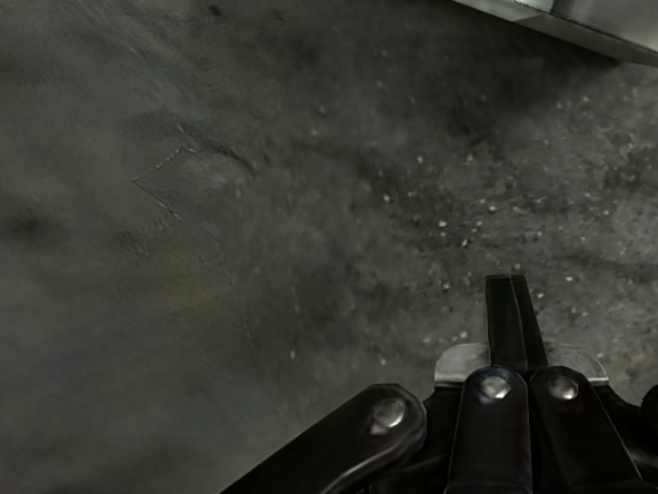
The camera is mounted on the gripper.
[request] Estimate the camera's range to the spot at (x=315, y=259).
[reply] Somewhere near 0.249 m.
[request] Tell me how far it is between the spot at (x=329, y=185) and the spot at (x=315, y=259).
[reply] approx 0.044 m
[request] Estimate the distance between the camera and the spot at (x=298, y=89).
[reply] Estimated at 0.208 m.
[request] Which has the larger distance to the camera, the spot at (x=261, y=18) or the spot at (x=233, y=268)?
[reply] The spot at (x=233, y=268) is farther.
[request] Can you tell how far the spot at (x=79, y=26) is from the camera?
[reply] Around 0.225 m.
